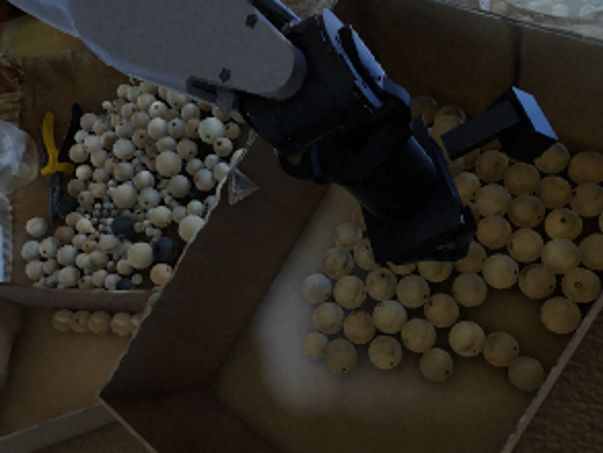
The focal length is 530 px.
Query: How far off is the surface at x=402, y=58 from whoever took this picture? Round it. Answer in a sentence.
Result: From where the picture was taken, the surface at x=402, y=58 is about 49 cm away.
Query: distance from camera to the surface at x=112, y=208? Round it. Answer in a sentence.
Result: The distance from the camera to the surface at x=112, y=208 comes out to 65 cm.
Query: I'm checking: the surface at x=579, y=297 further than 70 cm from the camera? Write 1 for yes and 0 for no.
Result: 0
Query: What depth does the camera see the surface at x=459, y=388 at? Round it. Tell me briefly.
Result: The surface at x=459, y=388 is at a depth of 46 cm.
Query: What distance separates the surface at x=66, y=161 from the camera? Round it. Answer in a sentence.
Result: In camera coordinates, the surface at x=66, y=161 has a depth of 69 cm.
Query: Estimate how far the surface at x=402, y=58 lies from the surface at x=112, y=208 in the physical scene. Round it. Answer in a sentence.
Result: A string stretched from the surface at x=112, y=208 to the surface at x=402, y=58 would measure 39 cm.
